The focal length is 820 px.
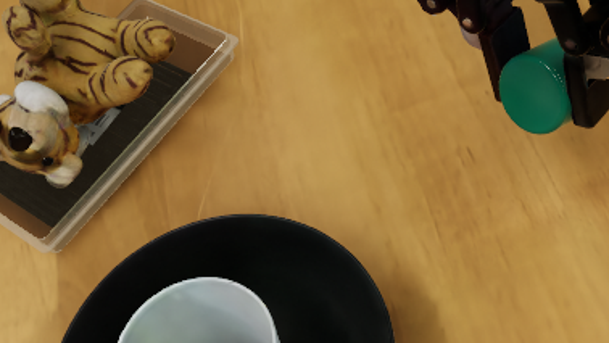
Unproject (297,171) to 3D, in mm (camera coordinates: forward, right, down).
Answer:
(520, -4, 0)

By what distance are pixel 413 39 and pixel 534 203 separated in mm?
154

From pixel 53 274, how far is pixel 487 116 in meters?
0.289

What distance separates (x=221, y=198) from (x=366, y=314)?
152 millimetres

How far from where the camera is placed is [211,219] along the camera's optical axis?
0.430 m

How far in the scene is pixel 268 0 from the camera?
61.6 cm

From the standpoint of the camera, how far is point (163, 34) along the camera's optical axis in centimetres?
52.4

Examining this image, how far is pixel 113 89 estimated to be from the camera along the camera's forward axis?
1.660 ft

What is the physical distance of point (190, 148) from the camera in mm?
552

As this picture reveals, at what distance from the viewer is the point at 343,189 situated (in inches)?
19.84

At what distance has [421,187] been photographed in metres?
0.491

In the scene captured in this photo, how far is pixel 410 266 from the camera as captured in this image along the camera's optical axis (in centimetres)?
46.3

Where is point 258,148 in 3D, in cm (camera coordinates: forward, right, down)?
(53.8, -3.0, -1.4)

